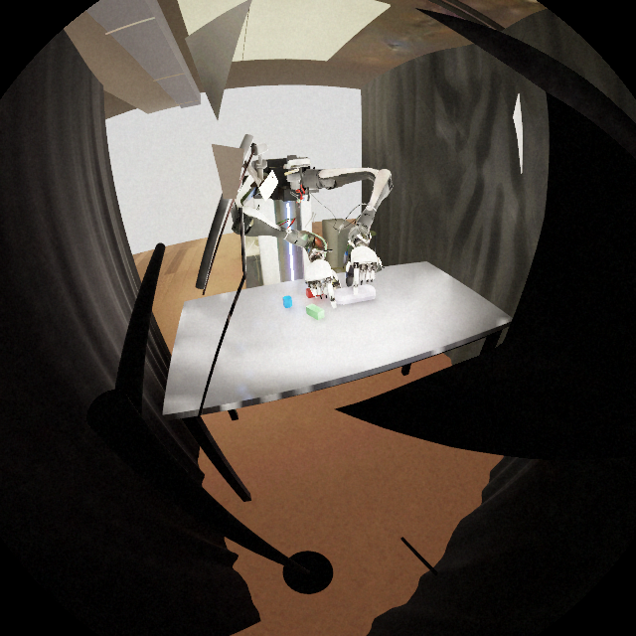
How far does the spot at [128, 363] lie from the point of view of this shot? A rough figure will do. Tell me briefly. Estimated at 4 inches.
What is the depth value of the spot at [48, 357]? A rough figure will do. Tell me briefly. Looks like 11 inches.
Say which is nearer to the lens: the spot at [169, 479] or the spot at [27, 274]. Answer in a sentence. The spot at [169, 479] is the nearer one.
For the spot at [425, 302] and the spot at [397, 418], whose distance to the camera is larger? Answer in a sentence. The spot at [425, 302] is further away.
What's the distance to the spot at [68, 248] from the camera position? A rough figure will do. Answer in a sentence. It's 16 inches away.
If I drew a straight line from the spot at [425, 302] to the spot at [68, 248], how long would it be? A rough figure will do. Answer in a sentence. The distance is about 45 inches.
